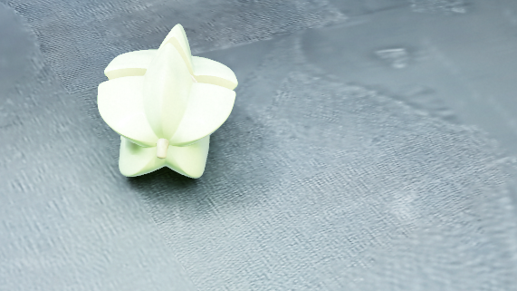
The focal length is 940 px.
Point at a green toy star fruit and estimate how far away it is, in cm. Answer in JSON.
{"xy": [151, 131], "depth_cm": 32.3}
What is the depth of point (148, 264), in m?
0.315
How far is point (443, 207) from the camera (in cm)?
34.9
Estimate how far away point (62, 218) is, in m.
0.329
